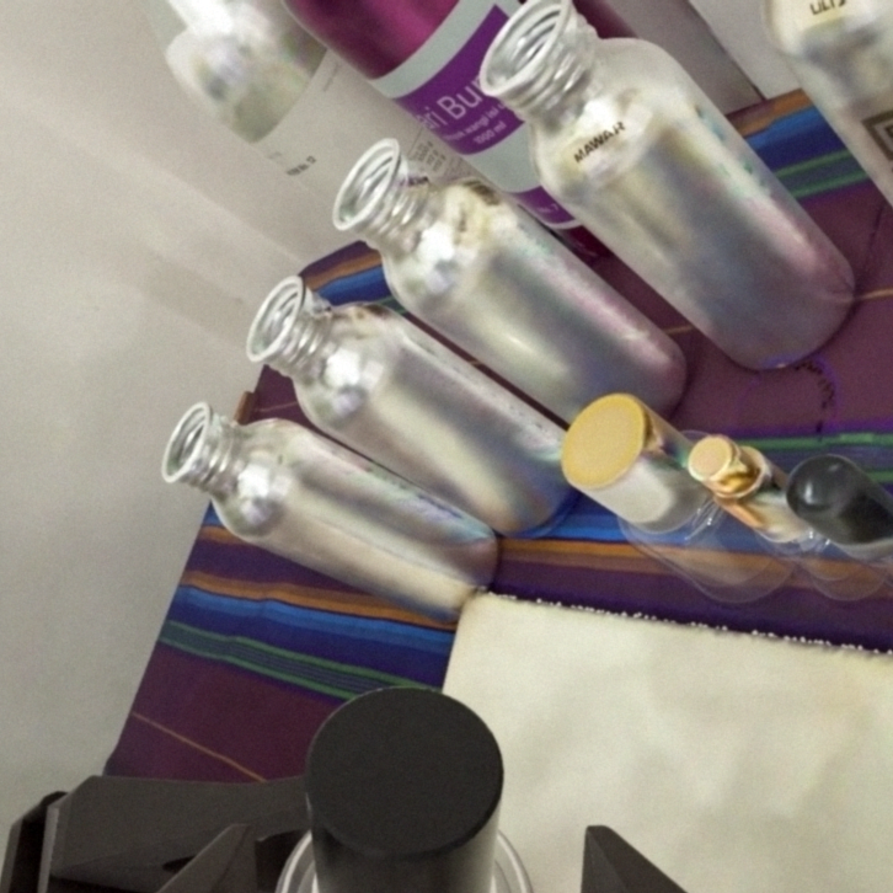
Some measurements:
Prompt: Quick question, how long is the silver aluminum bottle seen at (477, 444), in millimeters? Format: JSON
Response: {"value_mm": 156}

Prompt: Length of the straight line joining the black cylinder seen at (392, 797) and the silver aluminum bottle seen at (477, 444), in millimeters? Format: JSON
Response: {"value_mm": 239}

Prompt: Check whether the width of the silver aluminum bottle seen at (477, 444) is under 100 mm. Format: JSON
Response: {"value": true}

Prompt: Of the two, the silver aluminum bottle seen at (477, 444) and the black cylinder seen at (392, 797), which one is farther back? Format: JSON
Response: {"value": "silver aluminum bottle"}

